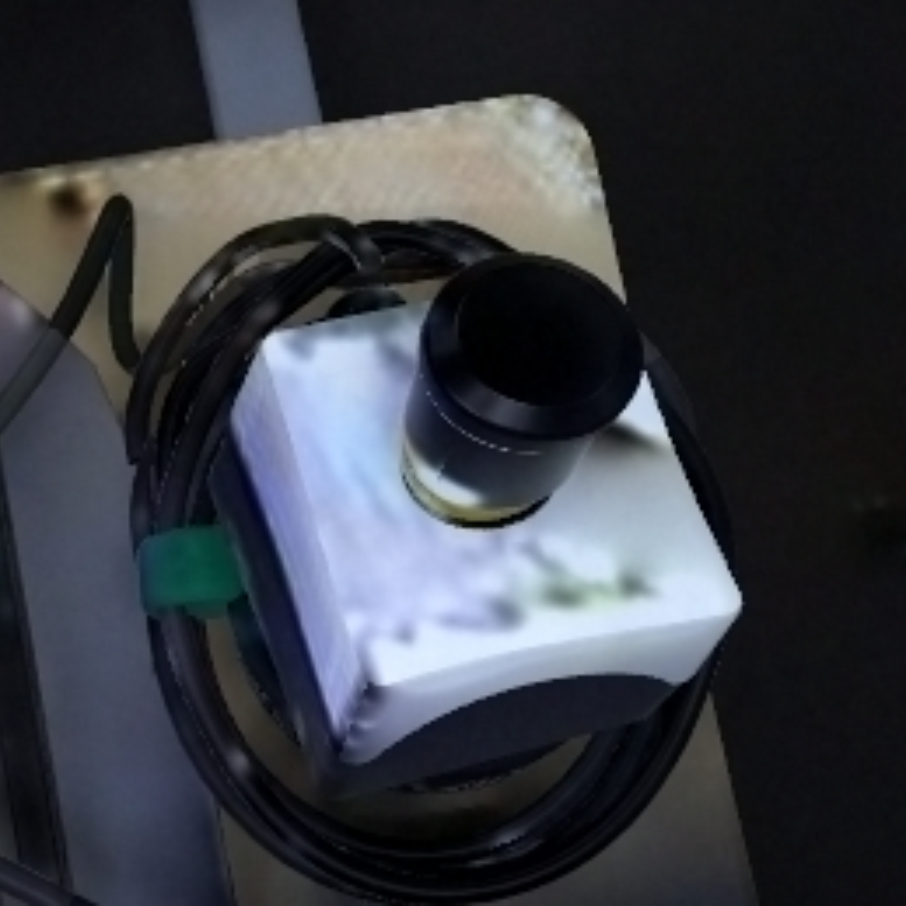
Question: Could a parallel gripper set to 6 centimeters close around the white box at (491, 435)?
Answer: no

